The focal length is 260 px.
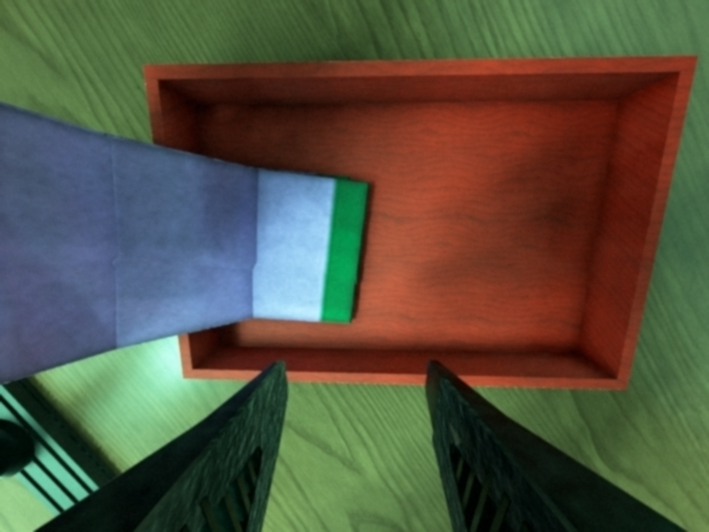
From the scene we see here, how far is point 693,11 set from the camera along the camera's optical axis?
0.558 ft

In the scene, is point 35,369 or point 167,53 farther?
point 167,53

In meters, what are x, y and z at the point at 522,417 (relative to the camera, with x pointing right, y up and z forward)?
(0.149, -0.133, 0.227)

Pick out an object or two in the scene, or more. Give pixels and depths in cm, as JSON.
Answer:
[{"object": "purple cloth", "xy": [76, 239], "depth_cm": 12.9}]

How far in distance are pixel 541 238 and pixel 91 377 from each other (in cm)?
40.3

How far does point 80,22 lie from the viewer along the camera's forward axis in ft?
0.602

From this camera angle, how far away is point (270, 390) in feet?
0.241

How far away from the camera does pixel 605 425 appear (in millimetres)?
226

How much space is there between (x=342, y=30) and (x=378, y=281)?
18.0cm

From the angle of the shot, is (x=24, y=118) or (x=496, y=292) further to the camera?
(x=496, y=292)

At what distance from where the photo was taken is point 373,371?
18.4 centimetres

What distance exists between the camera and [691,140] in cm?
18.4

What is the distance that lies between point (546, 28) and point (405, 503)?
0.405 meters

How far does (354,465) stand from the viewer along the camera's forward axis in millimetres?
242

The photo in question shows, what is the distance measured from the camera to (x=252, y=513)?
62 mm

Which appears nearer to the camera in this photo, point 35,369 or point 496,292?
point 35,369

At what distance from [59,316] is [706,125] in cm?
41.7

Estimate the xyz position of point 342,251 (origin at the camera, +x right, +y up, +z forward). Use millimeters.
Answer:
(-9, 11, 193)
